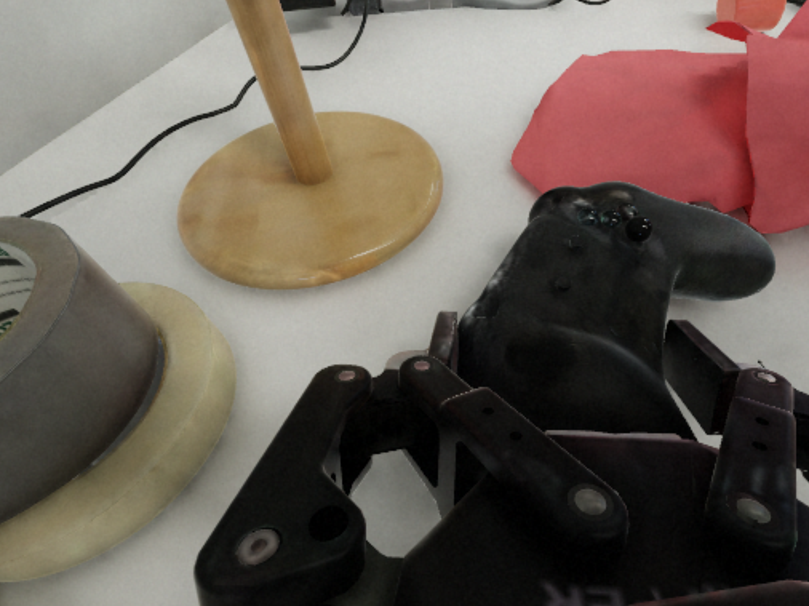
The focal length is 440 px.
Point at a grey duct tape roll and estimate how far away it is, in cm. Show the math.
Pixel: (79, 370)
Edge pixels: (7, 215), (7, 519)
Apparent size = 519 - 215 = 304 px
Real size: about 10.7 cm
Depth = focal length * real size / apparent size = 440 * 10.7 / 304 = 15.5 cm
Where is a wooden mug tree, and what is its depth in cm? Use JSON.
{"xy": [283, 187], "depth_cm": 27.1}
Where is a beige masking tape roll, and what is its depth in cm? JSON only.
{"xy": [189, 405], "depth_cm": 17.0}
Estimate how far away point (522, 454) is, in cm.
7.9
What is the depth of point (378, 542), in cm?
15.9
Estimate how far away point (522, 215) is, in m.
0.271
